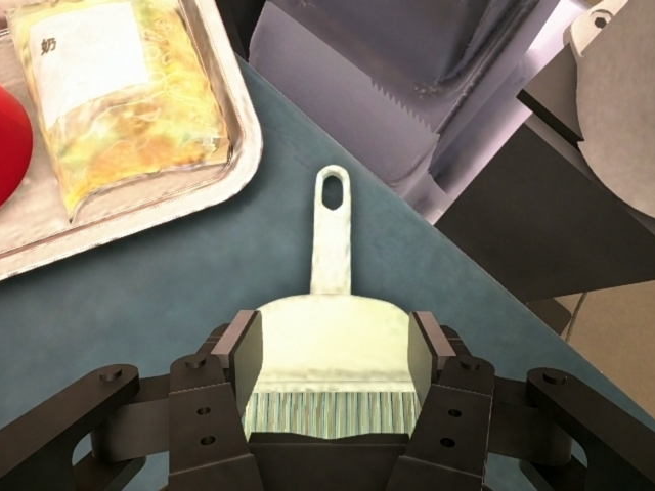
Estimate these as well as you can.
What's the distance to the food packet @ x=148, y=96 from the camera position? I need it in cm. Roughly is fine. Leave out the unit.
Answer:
25
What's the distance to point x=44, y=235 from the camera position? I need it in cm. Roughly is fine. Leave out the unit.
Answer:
27
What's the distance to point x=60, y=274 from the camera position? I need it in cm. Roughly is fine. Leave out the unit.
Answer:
26
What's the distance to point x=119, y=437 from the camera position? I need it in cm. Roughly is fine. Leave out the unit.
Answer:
10
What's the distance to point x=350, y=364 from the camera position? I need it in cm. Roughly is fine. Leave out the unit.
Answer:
24
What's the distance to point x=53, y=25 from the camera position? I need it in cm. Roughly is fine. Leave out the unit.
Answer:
26
